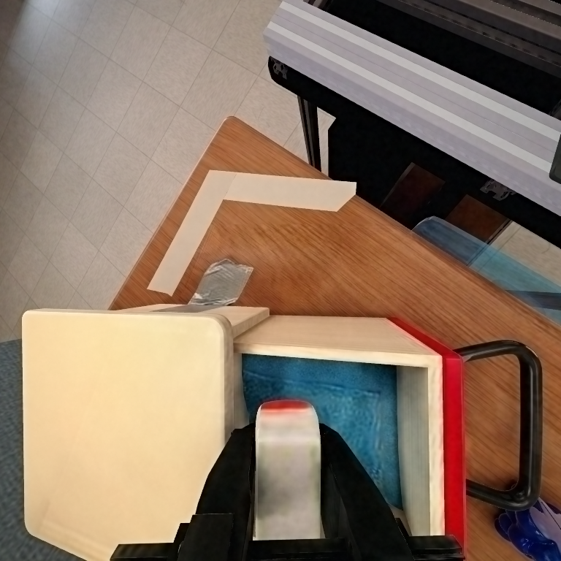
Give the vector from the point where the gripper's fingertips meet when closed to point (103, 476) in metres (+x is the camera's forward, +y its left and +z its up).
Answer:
(0.015, 0.104, -0.032)

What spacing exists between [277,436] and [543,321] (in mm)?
208

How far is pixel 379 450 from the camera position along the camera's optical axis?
124 millimetres

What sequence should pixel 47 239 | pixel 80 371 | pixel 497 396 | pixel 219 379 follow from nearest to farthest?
pixel 219 379
pixel 80 371
pixel 497 396
pixel 47 239

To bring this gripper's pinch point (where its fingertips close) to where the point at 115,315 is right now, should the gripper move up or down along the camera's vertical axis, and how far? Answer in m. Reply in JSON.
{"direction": "up", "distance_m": 0.061}

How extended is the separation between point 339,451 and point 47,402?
0.18 meters

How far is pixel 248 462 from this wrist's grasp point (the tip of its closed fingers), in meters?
0.03

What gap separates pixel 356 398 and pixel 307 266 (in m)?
0.11

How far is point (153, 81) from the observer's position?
3.396ft

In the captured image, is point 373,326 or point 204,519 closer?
point 204,519

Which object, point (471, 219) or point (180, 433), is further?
point (471, 219)

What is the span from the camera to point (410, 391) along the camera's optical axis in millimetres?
104

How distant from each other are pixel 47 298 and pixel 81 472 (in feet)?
5.86

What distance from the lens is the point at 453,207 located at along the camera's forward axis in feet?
1.76

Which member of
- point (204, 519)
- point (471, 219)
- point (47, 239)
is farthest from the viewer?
point (47, 239)

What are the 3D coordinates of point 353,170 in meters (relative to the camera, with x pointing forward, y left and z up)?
(0.419, -0.159, 0.238)

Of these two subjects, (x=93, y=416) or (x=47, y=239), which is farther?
(x=47, y=239)

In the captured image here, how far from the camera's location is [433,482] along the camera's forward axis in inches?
3.34

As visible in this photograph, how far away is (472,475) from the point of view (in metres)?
0.15

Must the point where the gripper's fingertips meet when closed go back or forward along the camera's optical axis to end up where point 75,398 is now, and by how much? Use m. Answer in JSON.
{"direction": "forward", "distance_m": 0.020}

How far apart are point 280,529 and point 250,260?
0.17 metres

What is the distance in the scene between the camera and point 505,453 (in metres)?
0.15

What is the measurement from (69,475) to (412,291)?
0.27 meters

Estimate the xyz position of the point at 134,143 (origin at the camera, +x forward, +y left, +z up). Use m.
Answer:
(1.069, 0.804, 0.756)

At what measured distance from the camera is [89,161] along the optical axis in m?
1.15

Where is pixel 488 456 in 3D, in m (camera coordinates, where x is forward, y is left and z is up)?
(0.150, -0.161, -0.137)

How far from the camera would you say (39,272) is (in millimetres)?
1266
